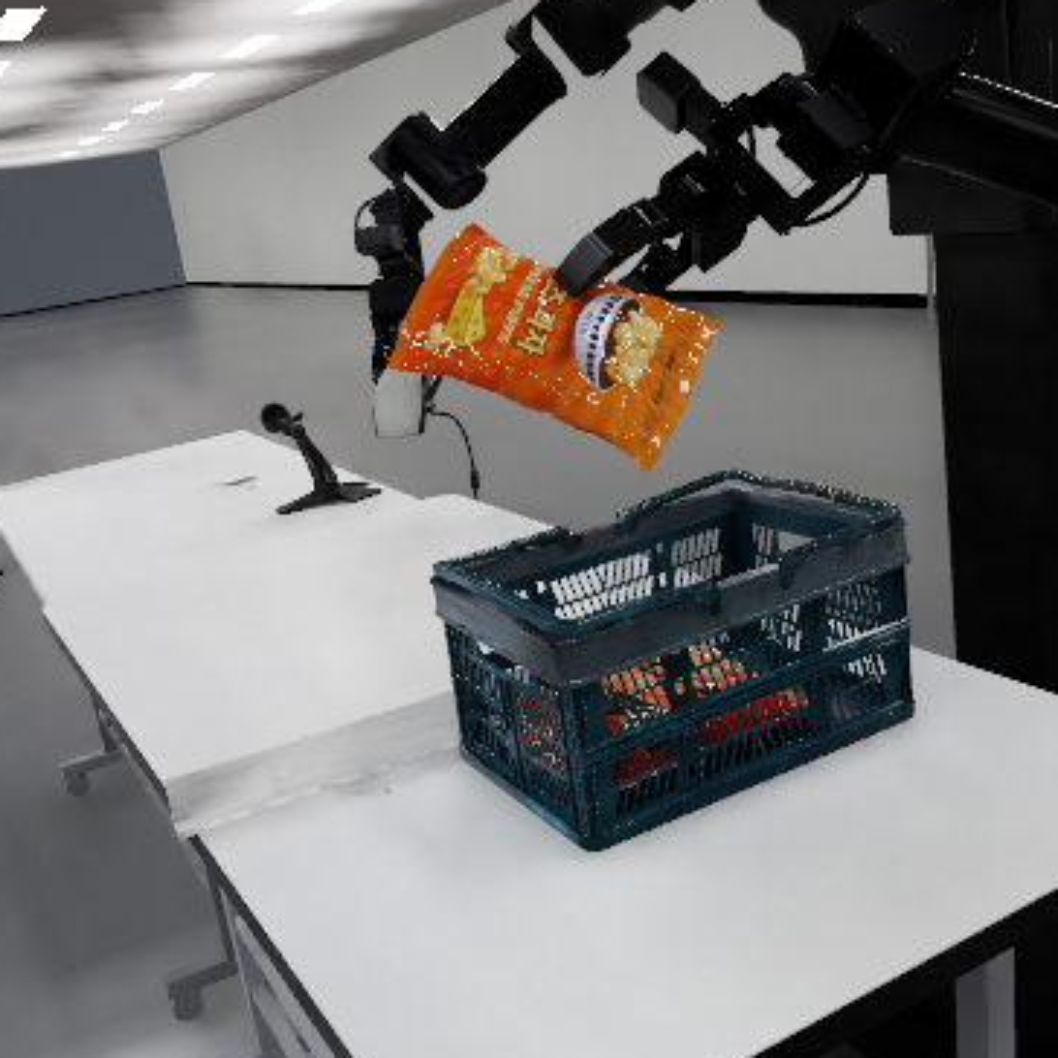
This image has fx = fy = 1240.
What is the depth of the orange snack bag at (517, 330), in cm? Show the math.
True span ≈ 22.2 cm
Edge pixels: (419, 290), (688, 399)
Span in pixels = sqrt((688 - 419)^2 + (399 - 290)^2) = 290 px
Depth = focal length * true span / span in pixels = 1240 * 22.2 / 290 = 94.9 cm
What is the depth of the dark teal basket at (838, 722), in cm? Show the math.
True span ≈ 35.3 cm
Edge pixels: (459, 725), (906, 582)
Span in pixels = sqrt((906 - 459)^2 + (725 - 582)^2) = 469 px
Depth = focal length * true span / span in pixels = 1240 * 35.3 / 469 = 93.3 cm
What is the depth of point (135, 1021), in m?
1.975
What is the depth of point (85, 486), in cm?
251.1
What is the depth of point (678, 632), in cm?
81.6
